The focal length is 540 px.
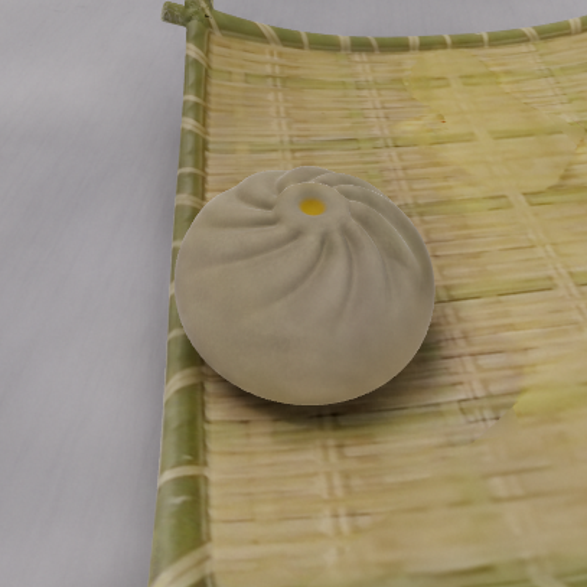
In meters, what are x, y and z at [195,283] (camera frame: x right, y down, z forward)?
(-0.019, -0.002, 0.110)

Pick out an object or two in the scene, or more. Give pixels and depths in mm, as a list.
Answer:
- beige steamed bun (305, 261): 102 mm

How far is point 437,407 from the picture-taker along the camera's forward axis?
119 mm

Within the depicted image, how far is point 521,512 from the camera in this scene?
0.102 meters

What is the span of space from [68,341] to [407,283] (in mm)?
94

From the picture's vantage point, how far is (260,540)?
94mm

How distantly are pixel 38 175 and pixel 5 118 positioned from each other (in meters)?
0.042

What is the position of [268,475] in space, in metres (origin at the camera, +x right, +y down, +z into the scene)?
(-0.004, 0.035, 0.106)

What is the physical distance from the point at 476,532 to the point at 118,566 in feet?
0.233

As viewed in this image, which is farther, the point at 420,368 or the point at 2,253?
the point at 2,253

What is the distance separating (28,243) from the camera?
0.174m

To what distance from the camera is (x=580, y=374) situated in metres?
0.123

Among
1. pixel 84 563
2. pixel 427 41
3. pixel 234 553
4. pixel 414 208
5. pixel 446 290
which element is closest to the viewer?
pixel 234 553

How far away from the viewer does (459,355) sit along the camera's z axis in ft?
0.421

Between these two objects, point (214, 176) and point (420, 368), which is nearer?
point (420, 368)

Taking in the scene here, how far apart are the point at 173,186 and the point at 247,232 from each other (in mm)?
91

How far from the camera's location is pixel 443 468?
0.109m

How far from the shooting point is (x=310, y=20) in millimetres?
265
